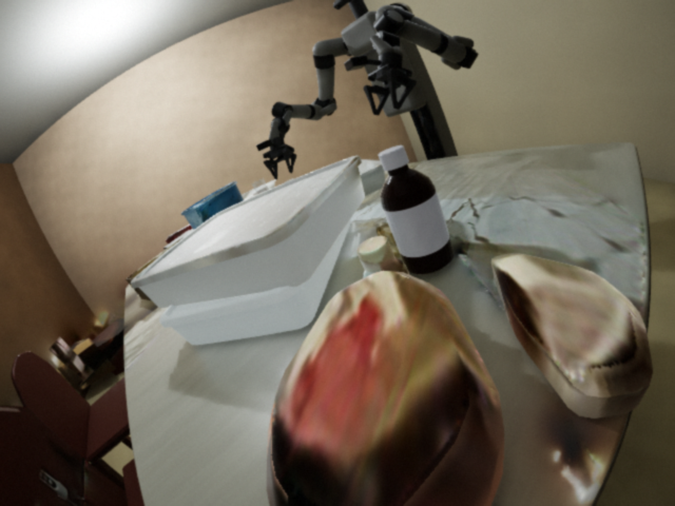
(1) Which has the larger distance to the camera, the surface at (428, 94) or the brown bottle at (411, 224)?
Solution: The surface at (428, 94).
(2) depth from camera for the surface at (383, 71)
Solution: 22.7 inches.
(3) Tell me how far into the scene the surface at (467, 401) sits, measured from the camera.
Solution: 4.2 inches.
